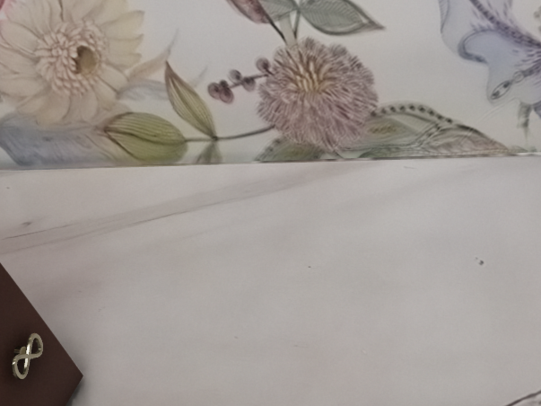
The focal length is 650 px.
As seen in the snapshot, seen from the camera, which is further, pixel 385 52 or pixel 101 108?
pixel 101 108

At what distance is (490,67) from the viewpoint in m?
0.465

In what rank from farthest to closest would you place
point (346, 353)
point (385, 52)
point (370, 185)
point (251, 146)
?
point (251, 146), point (385, 52), point (370, 185), point (346, 353)

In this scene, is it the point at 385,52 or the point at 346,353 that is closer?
the point at 346,353

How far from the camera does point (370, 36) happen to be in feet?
1.543

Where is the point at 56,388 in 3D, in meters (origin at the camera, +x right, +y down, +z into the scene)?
(-0.093, 0.081, 0.290)

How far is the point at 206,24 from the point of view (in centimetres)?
48.7

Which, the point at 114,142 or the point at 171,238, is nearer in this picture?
the point at 171,238

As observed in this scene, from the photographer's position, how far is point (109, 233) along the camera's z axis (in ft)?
1.384

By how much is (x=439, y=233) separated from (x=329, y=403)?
0.456 feet

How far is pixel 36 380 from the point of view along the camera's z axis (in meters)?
0.279

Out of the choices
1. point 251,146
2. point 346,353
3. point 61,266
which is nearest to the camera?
point 346,353

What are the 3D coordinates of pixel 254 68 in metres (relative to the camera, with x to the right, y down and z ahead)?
(-0.012, -0.101, 0.497)

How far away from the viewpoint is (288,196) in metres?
0.433

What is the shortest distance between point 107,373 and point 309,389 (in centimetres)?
9.8

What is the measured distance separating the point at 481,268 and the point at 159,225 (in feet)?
0.659

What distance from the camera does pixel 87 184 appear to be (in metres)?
0.484

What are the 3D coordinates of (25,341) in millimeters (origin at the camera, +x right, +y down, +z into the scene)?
(-101, 57, 276)

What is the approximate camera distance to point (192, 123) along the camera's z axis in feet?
1.723

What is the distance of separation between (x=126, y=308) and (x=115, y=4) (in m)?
0.247

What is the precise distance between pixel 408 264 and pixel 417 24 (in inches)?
7.67

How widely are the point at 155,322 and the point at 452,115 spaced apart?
27.6 cm

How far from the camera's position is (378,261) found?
0.358 m
